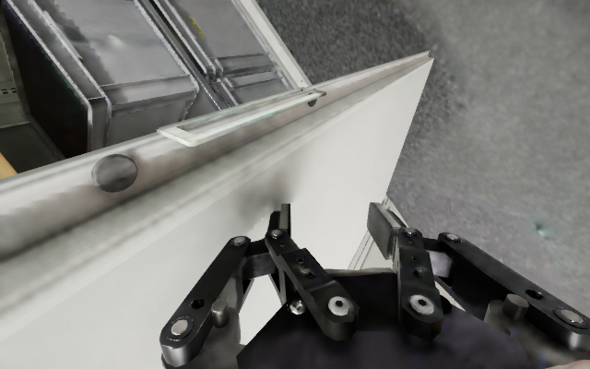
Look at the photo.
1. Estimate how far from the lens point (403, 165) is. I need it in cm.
The distance between the lens and point (403, 165) is 109.6 centimeters.
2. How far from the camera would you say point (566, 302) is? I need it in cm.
The depth of point (566, 302) is 98.8 centimeters.
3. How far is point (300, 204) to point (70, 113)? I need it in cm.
The distance separating point (300, 204) and point (70, 113) is roughly 83.8 centimeters.
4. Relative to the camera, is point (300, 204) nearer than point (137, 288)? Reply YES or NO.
NO
